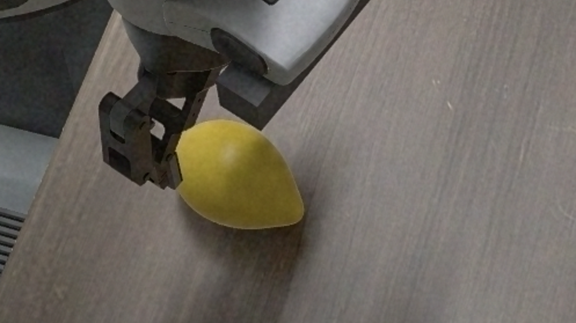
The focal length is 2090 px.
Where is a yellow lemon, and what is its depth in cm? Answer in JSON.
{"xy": [254, 191], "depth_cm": 120.4}
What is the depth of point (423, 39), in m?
1.30
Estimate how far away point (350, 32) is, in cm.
130.9
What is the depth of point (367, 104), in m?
1.28
